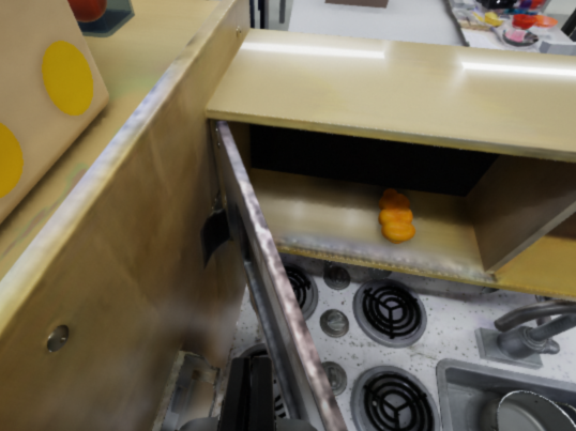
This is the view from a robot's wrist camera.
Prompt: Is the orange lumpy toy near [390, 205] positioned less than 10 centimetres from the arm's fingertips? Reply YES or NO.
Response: NO

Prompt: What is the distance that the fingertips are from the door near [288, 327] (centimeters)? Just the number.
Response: 3.8

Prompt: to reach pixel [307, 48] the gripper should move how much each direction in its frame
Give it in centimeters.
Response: right 4.7, then up 20.2, then forward 21.2

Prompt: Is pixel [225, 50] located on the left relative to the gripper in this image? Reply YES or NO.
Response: YES

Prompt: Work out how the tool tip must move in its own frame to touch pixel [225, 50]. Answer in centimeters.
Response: left 2.8, then up 18.3, then forward 17.2

